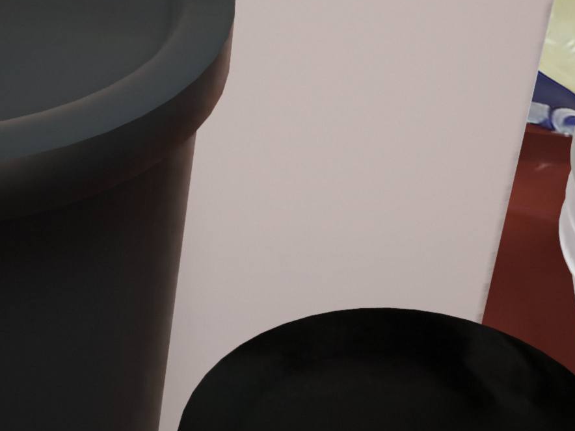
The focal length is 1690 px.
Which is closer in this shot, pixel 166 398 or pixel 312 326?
pixel 312 326

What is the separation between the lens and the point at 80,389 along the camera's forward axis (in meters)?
0.82

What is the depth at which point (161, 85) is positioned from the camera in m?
0.74

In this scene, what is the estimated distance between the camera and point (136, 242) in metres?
0.80

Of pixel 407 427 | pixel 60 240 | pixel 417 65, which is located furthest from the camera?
pixel 417 65

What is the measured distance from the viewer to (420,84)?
1.04m

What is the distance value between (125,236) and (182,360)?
0.38m

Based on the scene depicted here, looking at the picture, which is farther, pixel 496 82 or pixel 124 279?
pixel 496 82

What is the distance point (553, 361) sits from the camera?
1.00 meters

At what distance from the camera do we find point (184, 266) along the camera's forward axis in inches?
43.62

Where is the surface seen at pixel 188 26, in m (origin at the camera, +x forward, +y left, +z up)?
(0.784, 0.046, 0.088)

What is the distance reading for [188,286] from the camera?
3.669 ft

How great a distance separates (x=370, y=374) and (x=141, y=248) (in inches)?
9.34

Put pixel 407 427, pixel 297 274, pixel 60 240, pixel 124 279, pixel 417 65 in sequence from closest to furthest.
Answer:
1. pixel 60 240
2. pixel 124 279
3. pixel 407 427
4. pixel 417 65
5. pixel 297 274

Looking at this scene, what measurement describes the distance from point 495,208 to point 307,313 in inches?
5.76

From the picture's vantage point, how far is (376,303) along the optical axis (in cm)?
113.9

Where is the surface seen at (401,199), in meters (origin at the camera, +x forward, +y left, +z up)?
(1.088, -0.074, 0.010)

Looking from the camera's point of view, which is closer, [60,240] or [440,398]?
[60,240]

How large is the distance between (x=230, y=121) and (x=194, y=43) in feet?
0.89

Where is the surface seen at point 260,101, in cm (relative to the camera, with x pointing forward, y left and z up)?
(103.5, 1.7, 7.0)

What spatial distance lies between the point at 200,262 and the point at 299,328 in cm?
12.1

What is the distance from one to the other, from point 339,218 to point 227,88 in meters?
0.12

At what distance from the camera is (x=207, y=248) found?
3.610 ft
